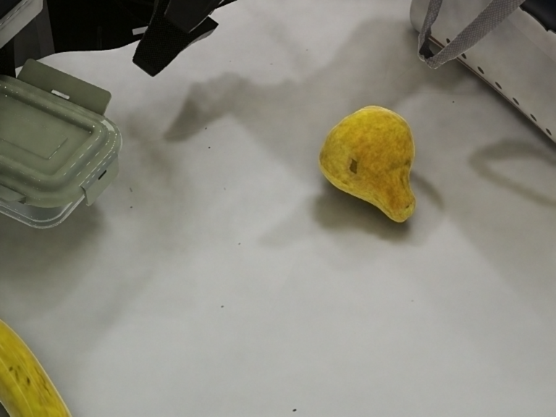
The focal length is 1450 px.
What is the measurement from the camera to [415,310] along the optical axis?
1061 millimetres

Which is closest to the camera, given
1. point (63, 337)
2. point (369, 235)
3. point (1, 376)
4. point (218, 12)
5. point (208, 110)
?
point (1, 376)

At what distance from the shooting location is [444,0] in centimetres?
121.8

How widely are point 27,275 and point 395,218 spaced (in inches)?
10.97

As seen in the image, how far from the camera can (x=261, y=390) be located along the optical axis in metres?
1.011

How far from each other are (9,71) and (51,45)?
1.967 feet

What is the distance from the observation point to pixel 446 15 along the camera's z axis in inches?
48.01

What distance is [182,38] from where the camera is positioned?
3.855 ft

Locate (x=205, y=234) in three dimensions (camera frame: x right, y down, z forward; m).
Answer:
(-0.055, 0.020, 1.107)

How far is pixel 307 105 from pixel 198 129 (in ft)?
0.308

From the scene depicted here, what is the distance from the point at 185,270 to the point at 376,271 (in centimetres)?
14.2

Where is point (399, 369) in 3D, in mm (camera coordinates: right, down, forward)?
(86, 114, 1025)

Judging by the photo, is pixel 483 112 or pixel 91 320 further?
pixel 483 112

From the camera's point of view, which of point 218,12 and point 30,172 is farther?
point 218,12

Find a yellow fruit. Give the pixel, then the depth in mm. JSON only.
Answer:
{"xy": [368, 156], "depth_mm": 1088}

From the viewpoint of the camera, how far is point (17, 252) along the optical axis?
109.3cm

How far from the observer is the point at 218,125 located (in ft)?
3.895

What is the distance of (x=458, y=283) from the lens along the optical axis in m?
1.079
